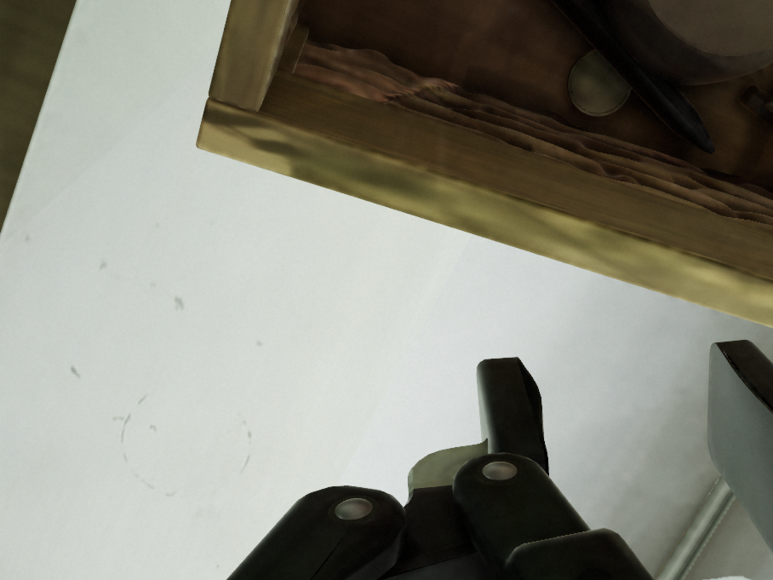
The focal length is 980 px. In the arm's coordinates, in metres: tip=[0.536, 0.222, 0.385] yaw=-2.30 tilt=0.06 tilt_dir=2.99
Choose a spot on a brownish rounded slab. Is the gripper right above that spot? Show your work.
Brownish rounded slab: pixel (678, 15)
Going straight down, the gripper lands at: (435, 73)
Gap right in the image ≈ 0.050 m
Gap up in the image ≈ 0.050 m
Image right, in the arm's axes = (cos(yaw), sin(yaw)) = (cos(-2.30), sin(-2.30)) = (-0.666, -0.746)
Image up, in the arm's axes = (-sin(yaw), cos(yaw)) = (0.746, -0.666)
Move = gap right · image right + gap up · image up = 0.050 · (-0.666, -0.746) + 0.050 · (0.746, -0.666) = (0.004, -0.071) m
Target = tip + move = (0.536, 0.222) + (0.004, -0.071) = (0.540, 0.151) m
Distance to move = √(0.004² + (-0.071)²) = 0.071 m
Lined up (within 0.02 m)? 0.071 ≥ 0.02, so no
